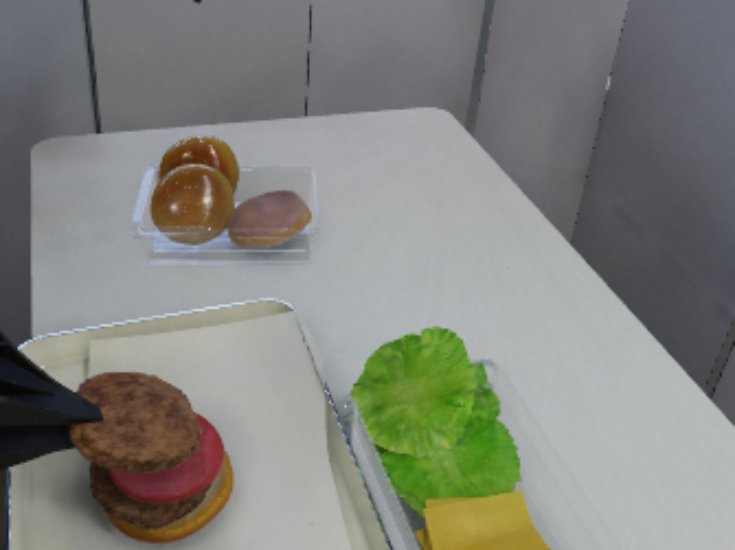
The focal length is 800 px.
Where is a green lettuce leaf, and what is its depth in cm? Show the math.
Location: (400, 369)
Opposite edges: (395, 339), (439, 451)
Apparent size = √((439 − 395)² + (451 − 339)²) = 120 px
True size ≈ 10.0 cm
Depth = focal length × true size ÷ apparent size = 800 × 10.0 ÷ 120 = 66.7 cm
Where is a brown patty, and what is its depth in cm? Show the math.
Location: (141, 439)
Opposite edges: (83, 422), (196, 422)
Apparent size = 196 − 83 = 113 px
True size ≈ 7.8 cm
Depth = focal length × true size ÷ apparent size = 800 × 7.8 ÷ 113 = 55.2 cm
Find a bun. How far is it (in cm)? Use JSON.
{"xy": [194, 524], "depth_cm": 57.9}
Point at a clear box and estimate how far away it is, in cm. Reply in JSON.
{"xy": [556, 502], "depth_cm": 60.6}
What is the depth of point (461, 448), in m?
0.642
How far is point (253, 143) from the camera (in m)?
1.110
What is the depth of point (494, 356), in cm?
79.4
